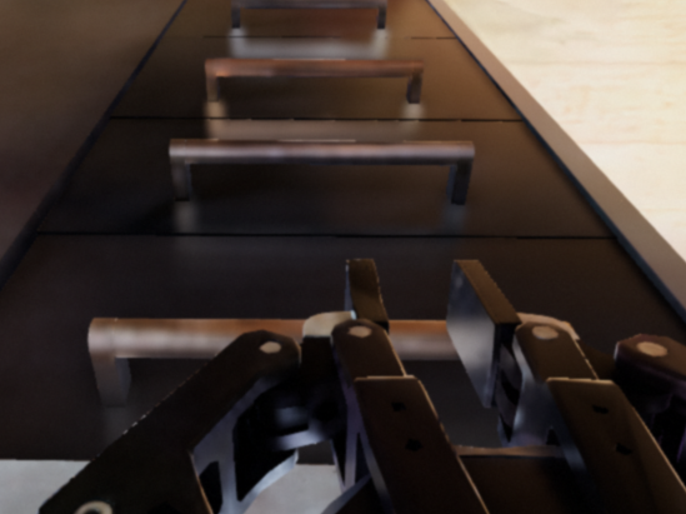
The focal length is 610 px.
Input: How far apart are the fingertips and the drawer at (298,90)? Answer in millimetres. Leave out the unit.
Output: 367
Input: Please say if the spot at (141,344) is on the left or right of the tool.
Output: left
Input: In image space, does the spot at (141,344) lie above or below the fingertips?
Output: below
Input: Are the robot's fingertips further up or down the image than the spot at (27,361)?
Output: up
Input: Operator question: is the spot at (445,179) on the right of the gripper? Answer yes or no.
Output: yes
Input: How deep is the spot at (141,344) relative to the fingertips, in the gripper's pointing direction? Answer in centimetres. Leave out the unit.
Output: 2.7
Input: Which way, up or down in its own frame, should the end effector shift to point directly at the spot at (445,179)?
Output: down
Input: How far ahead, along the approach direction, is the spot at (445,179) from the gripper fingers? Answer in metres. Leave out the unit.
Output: 0.214
